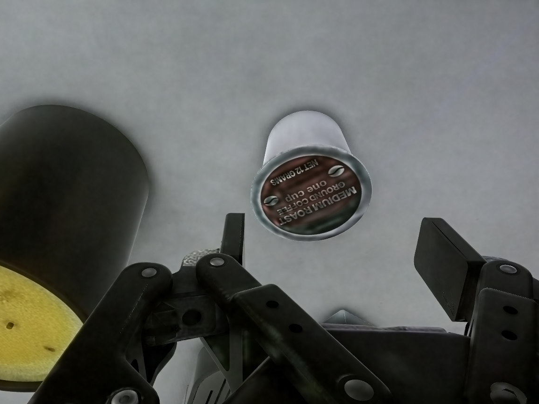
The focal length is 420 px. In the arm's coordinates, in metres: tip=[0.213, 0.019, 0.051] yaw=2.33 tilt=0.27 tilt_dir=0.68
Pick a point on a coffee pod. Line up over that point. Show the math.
Coffee pod: pixel (296, 169)
Where the gripper would land: (325, 210)
Error right in the image ≈ -0.014 m
Error up in the image ≈ 0.020 m
Image right, in the arm's axes = (cos(yaw), sin(yaw)) = (cos(2.33), sin(2.33)) = (-0.688, 0.725)
Image up, in the arm's axes = (-sin(yaw), cos(yaw)) = (-0.725, -0.688)
Move = error right × image right + error up × image up = -0.014 × (-0.688, 0.725) + 0.020 × (-0.725, -0.688) = (-0.005, -0.024) m
Goal = tip + move = (0.213, 0.019) + (-0.005, -0.024) = (0.208, -0.005) m
Length of the move = √((-0.005)² + (-0.024)²) = 0.025 m
Lined up to begin with (within 0.02 m)? 0.025 ≥ 0.02, so no
